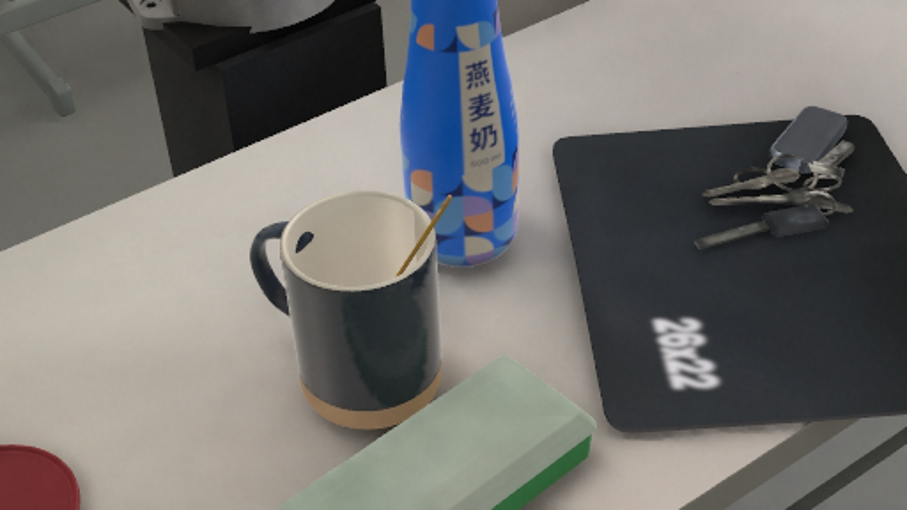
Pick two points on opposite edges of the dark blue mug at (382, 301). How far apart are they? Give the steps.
Physical size ≈ 8.1 cm
Endpoints: (294, 339), (437, 278)
Apparent size = √((437 - 294)² + (339 - 278)²) = 155 px
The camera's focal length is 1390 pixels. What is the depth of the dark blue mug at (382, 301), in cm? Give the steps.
Depth = focal length × physical size / apparent size = 1390 × 8.1 / 155 = 72.6 cm
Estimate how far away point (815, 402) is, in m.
0.736
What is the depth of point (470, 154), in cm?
77.1
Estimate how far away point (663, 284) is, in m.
0.804
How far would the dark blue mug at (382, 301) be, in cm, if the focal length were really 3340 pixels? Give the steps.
Depth = focal length × physical size / apparent size = 3340 × 8.1 / 155 = 174.5 cm
